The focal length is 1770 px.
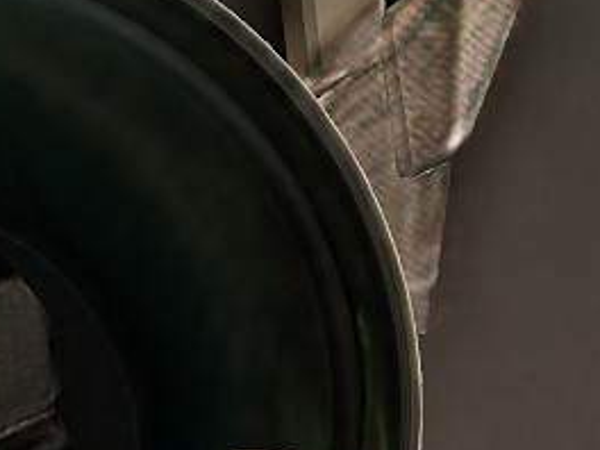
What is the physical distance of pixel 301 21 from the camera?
214mm

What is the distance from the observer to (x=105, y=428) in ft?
0.648

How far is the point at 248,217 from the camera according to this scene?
15.4 centimetres

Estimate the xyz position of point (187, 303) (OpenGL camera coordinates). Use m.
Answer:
(-0.011, -0.008, -0.178)

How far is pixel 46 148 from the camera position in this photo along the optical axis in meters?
0.175

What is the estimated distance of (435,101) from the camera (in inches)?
8.42

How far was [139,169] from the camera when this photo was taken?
0.547 ft

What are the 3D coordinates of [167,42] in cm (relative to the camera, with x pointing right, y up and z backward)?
(-1.1, 1.5, -14.7)

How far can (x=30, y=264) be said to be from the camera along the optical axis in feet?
0.652

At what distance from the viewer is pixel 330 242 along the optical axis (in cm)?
14.7

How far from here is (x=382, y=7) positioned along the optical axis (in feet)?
0.710
